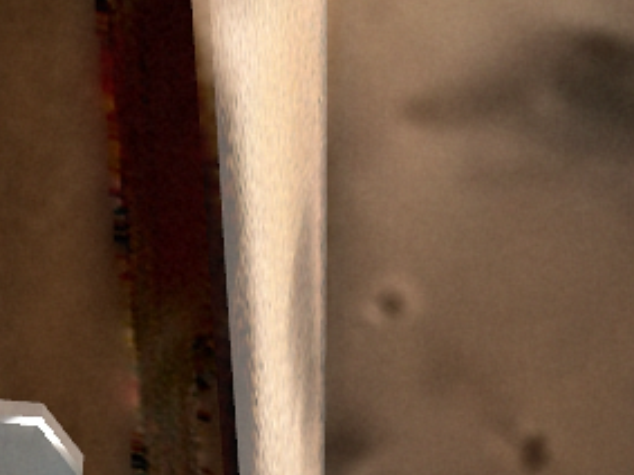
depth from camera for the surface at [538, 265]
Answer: 159 millimeters or so.
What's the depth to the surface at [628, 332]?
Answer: The surface at [628, 332] sits about 161 millimeters away.
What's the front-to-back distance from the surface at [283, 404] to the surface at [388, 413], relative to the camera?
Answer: The surface at [388, 413] is farther by 38 millimeters.
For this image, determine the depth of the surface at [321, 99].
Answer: The depth is 151 millimeters.
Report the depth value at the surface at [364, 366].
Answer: It's roughly 165 millimeters from the lens.
